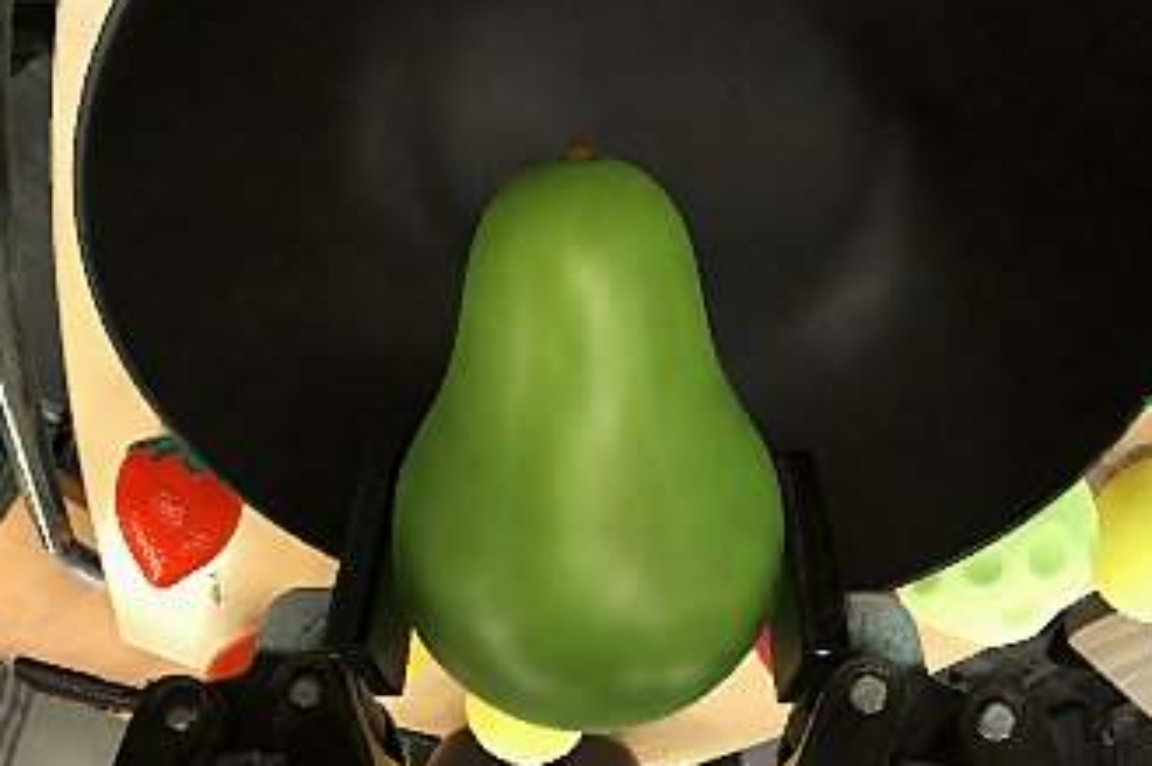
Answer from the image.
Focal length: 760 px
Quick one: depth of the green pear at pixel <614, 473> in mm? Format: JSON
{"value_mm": 94}
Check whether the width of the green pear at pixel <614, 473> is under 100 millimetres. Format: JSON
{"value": true}
